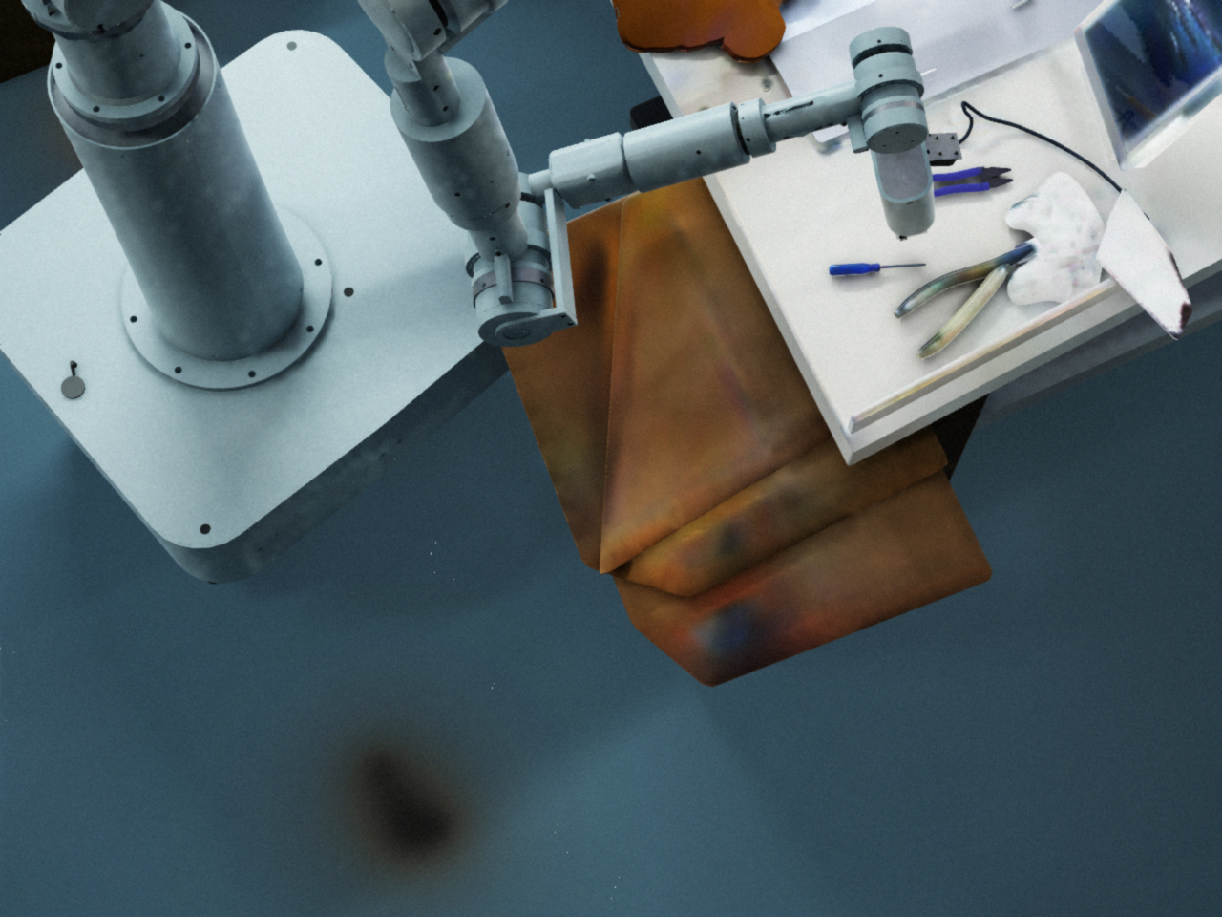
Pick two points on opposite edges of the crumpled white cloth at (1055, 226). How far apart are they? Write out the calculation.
True size: about 13.4 cm
Opposite edges: (1054, 173), (1057, 301)
Apparent size = sqrt((1057 - 1054)^2 + (301 - 173)^2) = 128 px
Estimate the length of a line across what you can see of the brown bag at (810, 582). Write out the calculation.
True size: about 34.5 cm
Opposite edges: (645, 636), (972, 530)
Apparent size = sqrt((972 - 645)^2 + (636 - 530)^2) = 344 px
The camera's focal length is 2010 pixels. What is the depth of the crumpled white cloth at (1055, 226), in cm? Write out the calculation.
Distance = focal length * true size / apparent size = 2010 * 13.4 / 128 = 210.4 cm
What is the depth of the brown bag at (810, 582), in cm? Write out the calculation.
Distance = focal length * true size / apparent size = 2010 * 34.5 / 344 = 201.6 cm
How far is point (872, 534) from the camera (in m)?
2.011
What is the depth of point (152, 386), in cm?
236.2
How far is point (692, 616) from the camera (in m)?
1.984
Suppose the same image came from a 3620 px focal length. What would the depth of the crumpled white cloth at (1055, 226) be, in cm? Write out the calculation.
Distance = focal length * true size / apparent size = 3620 * 13.4 / 128 = 379.0 cm
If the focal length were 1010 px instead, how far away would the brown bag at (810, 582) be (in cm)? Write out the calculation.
Distance = focal length * true size / apparent size = 1010 * 34.5 / 344 = 101.3 cm
